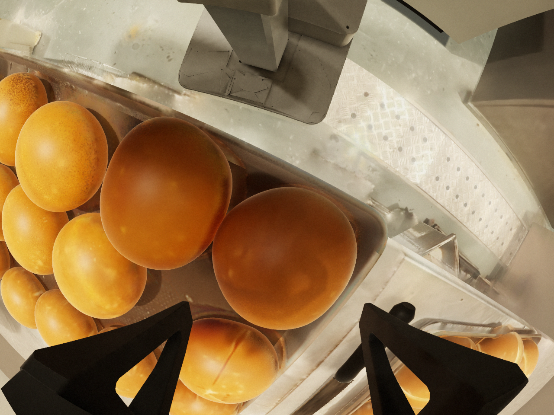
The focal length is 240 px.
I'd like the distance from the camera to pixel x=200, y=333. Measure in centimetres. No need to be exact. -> 18
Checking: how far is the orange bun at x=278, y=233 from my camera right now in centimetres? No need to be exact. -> 13
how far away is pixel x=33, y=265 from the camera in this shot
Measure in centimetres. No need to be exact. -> 15
